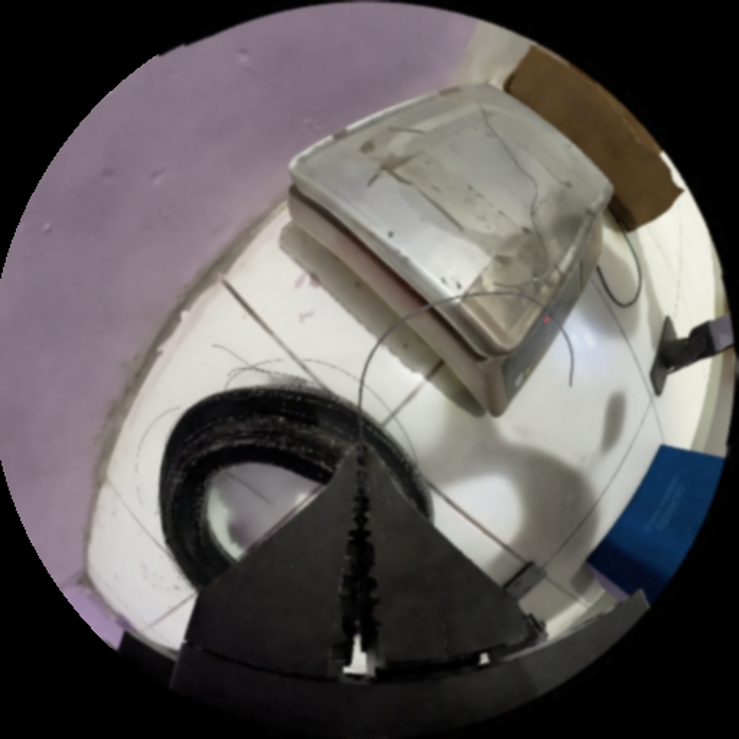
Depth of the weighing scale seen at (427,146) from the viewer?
~0.162 m
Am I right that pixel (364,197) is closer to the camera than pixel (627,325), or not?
yep
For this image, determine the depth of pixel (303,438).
~0.211 m
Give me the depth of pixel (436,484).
~0.287 m
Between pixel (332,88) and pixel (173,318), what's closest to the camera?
pixel (332,88)
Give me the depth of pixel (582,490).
~0.299 m
